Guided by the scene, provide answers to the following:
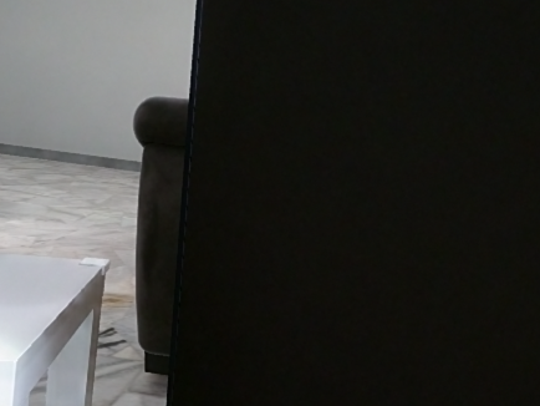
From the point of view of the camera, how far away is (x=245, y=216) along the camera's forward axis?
31.2 cm

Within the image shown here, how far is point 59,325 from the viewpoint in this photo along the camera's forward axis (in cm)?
57.7

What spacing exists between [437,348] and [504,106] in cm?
11.6

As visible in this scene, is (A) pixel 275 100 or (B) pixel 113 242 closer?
(A) pixel 275 100

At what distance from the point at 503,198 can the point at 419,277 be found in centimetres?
5.3

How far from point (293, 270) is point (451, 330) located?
0.282ft

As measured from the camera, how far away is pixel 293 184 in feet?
0.969

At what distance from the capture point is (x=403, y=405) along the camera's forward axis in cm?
27.5

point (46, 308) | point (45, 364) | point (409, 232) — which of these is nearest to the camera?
point (409, 232)

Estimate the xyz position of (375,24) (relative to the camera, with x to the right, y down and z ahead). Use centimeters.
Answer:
(5.0, -8.4, 26.5)

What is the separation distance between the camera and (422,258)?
10.39 inches

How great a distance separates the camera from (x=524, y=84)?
9.24 inches

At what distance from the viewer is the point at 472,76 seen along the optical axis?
0.245 metres

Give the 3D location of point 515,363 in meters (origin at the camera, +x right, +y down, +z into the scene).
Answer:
(0.110, 0.072, 0.247)

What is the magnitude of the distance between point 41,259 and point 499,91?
0.658 metres

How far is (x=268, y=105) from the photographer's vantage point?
29.9 cm

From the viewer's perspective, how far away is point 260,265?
310 millimetres

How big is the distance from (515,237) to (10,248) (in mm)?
2129

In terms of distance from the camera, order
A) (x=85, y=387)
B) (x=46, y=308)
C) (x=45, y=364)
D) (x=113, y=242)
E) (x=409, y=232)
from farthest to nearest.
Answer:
(x=113, y=242) > (x=85, y=387) > (x=46, y=308) > (x=45, y=364) > (x=409, y=232)

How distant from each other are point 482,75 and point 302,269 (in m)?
0.130

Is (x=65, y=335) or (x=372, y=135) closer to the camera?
(x=372, y=135)

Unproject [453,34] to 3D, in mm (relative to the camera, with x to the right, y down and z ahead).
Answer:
(82, -75, 248)
